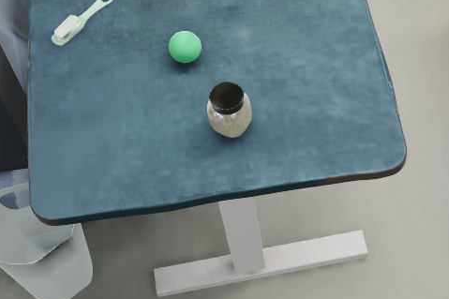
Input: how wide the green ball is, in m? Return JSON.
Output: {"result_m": 0.07}
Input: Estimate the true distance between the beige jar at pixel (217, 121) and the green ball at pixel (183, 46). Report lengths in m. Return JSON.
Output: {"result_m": 0.20}
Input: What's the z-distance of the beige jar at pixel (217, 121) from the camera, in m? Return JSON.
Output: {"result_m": 1.91}
